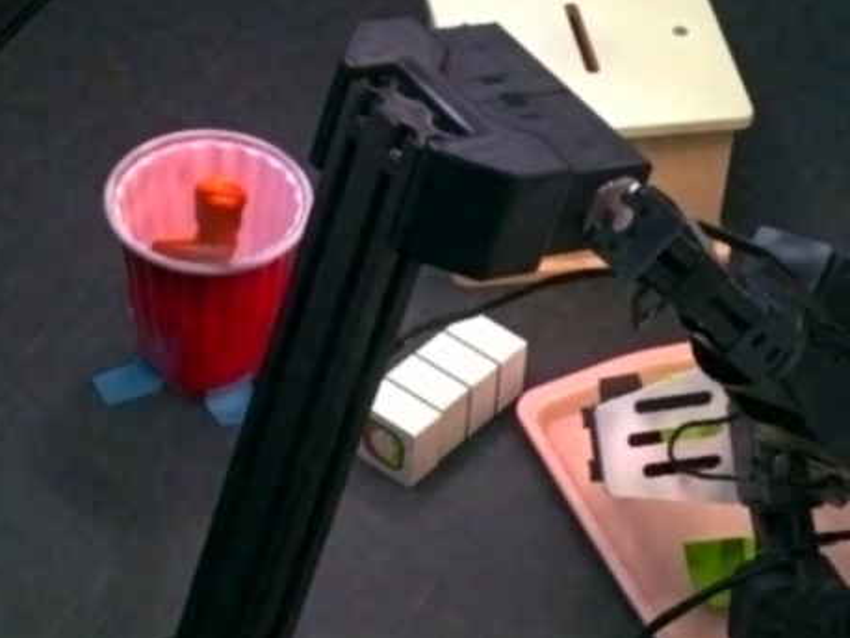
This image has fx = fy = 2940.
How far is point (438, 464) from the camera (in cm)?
146.9
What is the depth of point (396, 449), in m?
1.446
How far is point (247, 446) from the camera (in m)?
1.039
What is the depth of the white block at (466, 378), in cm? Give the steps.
Actual size ≈ 5.0 cm
Edge pixels: (439, 334), (490, 417)
Size in pixels = √((490 − 439)² + (417 − 334)²) = 97 px
Depth = focal length × actual size ÷ size in pixels = 2940 × 5.0 ÷ 97 = 151.5 cm
